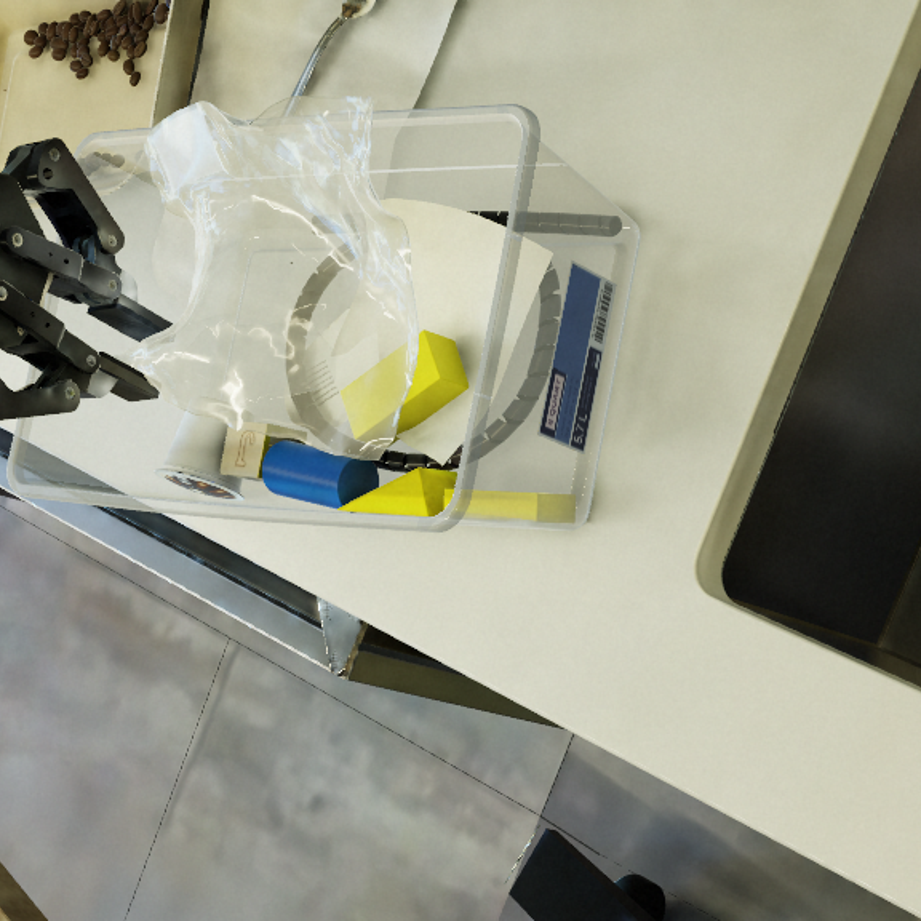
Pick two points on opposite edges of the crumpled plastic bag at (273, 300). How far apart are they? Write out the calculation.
True size ≈ 14.7 cm
Edge pixels: (254, 431), (303, 96)
Size in the image = √((303 - 254)² + (431 - 96)²) = 339 px
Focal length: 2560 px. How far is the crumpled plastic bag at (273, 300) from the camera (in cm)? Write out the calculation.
Depth = focal length · true size / size in the image = 2560 · 14.7 / 339 = 111.0 cm
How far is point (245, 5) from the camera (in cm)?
146.0
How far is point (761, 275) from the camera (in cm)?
118.0
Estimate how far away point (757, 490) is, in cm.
118.3
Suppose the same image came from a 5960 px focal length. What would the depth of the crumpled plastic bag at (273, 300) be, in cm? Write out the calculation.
Depth = focal length · true size / size in the image = 5960 · 14.7 / 339 = 258.4 cm
